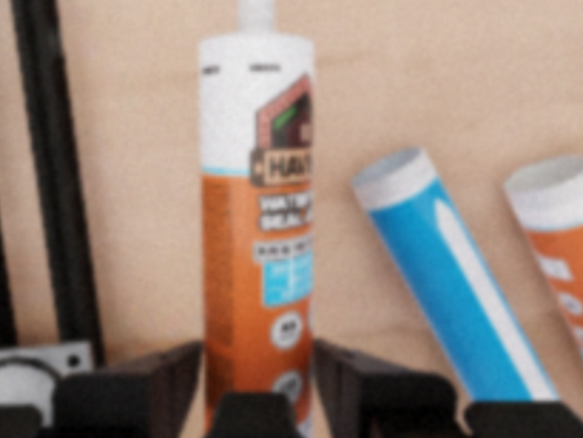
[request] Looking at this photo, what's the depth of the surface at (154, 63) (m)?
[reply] ~0.258 m.
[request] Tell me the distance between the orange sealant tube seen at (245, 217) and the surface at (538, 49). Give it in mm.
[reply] ~234 mm.
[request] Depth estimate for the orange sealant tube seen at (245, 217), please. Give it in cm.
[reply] ~16.5 cm.
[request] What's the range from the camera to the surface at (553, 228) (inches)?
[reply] ~10.2 in.
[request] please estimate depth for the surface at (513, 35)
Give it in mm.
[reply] ~269 mm.
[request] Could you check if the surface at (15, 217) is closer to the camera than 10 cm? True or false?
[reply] False.
